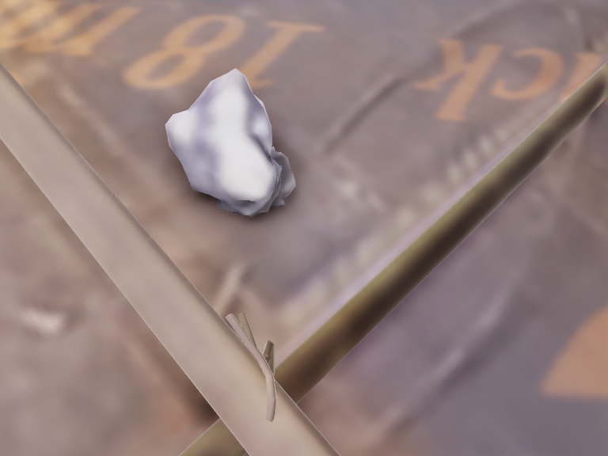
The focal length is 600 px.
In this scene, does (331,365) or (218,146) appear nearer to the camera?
(331,365)

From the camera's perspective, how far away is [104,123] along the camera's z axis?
16.5 cm

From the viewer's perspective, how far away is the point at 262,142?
0.148 m

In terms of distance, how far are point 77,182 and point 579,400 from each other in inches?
4.54

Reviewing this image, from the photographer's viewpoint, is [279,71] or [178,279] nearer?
[178,279]

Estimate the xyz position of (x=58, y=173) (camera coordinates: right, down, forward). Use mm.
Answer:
(-49, -11, 121)

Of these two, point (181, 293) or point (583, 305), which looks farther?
point (583, 305)

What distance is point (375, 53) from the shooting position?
192 millimetres

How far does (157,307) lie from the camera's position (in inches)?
4.17

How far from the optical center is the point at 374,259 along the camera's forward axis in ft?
0.483

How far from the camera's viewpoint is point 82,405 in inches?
4.77

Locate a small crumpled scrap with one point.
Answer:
(238, 175)

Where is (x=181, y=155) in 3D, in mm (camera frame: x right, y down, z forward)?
(-30, -18, 149)

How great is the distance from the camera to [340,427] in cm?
12.3

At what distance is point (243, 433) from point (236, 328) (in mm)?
17

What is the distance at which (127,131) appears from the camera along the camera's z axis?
16.4 cm

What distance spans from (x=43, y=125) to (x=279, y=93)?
0.235ft

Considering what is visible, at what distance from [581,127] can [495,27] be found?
49mm
